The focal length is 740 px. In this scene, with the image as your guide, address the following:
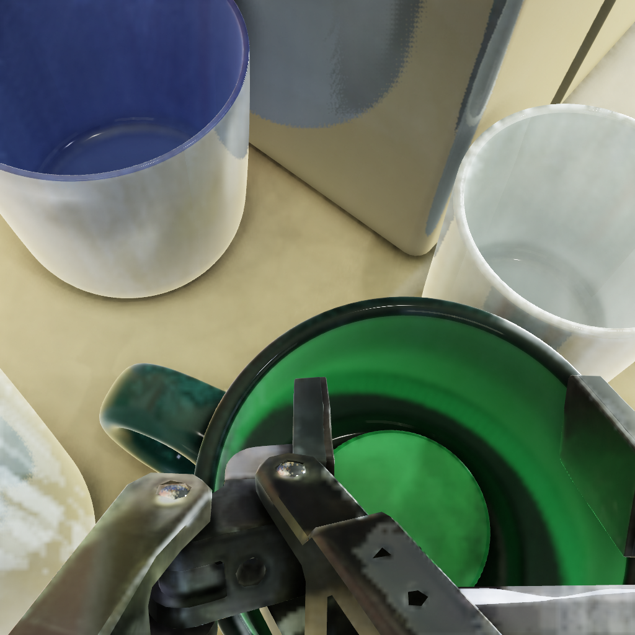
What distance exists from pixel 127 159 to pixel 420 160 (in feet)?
0.416

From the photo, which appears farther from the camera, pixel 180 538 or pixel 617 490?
pixel 617 490

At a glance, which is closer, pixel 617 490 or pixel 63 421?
pixel 617 490

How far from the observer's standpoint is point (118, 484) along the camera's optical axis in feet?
0.812

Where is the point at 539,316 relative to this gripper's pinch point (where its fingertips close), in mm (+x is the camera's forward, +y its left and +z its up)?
(22, -29, 21)

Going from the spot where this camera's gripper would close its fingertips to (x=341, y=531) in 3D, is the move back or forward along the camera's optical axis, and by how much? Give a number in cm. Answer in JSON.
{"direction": "back", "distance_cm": 7.4}

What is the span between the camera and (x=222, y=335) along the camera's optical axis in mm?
273

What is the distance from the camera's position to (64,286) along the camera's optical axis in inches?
10.98

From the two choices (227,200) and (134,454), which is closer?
(134,454)

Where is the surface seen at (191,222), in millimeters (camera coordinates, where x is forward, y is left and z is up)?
(238, 41, 30)

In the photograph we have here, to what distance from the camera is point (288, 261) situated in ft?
0.944

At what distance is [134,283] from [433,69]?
124 mm

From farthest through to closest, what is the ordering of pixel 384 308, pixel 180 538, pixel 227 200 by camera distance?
pixel 227 200
pixel 384 308
pixel 180 538

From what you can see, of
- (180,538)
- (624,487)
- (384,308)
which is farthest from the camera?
(384,308)

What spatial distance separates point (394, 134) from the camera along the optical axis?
9.34 inches

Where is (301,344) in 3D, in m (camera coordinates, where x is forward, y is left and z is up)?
(0.179, 0.004, -0.007)

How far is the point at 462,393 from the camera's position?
0.217 metres

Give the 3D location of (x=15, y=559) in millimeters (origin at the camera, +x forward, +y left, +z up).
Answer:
(159, 65, -52)

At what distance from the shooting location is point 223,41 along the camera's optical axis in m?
0.247

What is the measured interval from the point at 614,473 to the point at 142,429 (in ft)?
0.353

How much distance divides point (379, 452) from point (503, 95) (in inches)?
4.52

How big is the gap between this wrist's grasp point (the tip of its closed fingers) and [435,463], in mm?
67

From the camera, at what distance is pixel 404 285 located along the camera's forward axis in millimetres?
285

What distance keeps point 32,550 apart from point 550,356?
0.129 metres

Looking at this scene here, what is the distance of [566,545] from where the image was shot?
0.196m

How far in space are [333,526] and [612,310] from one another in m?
0.201

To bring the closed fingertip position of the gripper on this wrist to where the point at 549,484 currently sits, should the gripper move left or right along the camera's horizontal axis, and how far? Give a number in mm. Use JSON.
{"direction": "right", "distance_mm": 36}
